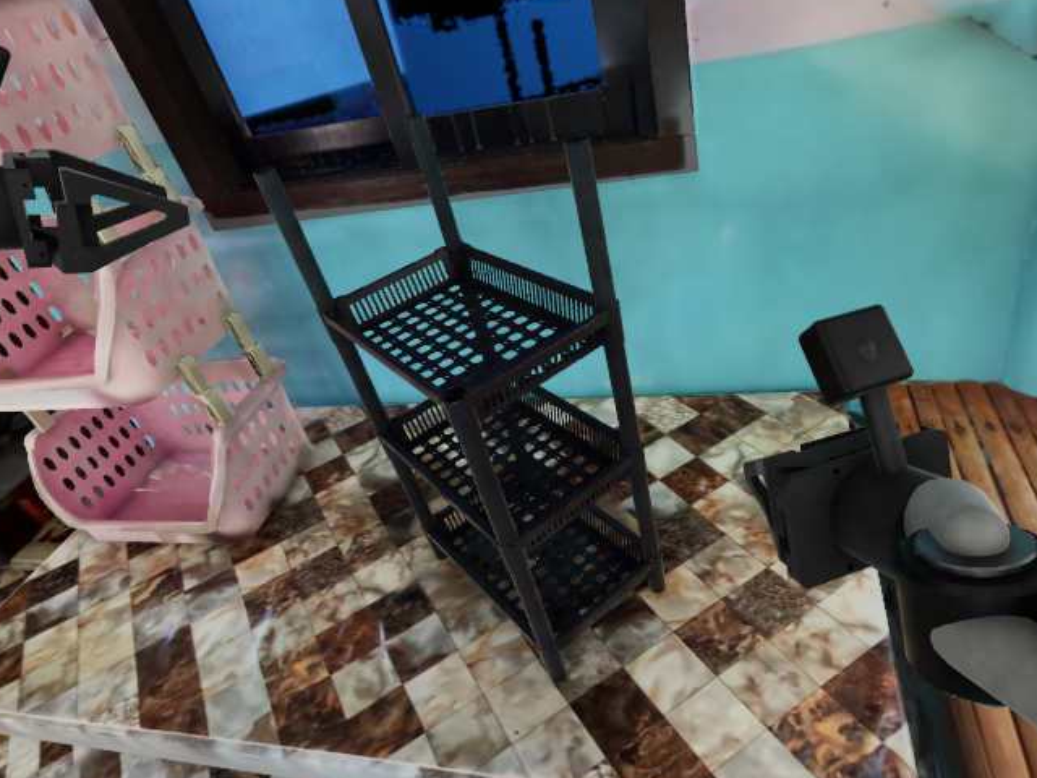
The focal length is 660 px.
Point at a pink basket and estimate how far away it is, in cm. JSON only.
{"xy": [188, 503], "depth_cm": 103.8}
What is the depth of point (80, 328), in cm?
100.7
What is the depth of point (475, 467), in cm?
49.9
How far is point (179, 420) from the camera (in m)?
1.125
